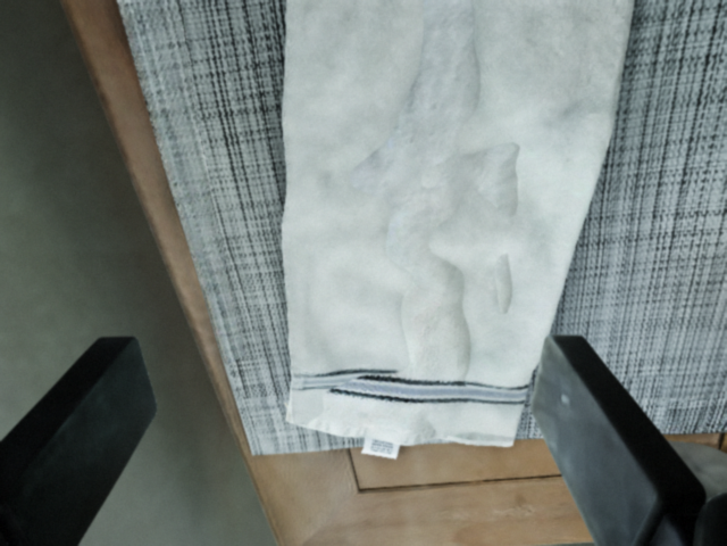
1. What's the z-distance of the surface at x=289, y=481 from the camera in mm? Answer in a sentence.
The camera is separated from the surface at x=289, y=481 by 323 mm.
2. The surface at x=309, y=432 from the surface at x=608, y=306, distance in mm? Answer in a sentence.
Measured in 3D, the distance from the surface at x=309, y=432 to the surface at x=608, y=306 is 210 mm.
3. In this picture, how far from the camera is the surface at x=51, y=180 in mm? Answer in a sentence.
From the lens, the surface at x=51, y=180 is about 275 mm away.
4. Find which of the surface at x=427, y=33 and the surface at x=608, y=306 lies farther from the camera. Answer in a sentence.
Between the surface at x=427, y=33 and the surface at x=608, y=306, the greater distance from the camera belongs to the surface at x=608, y=306.
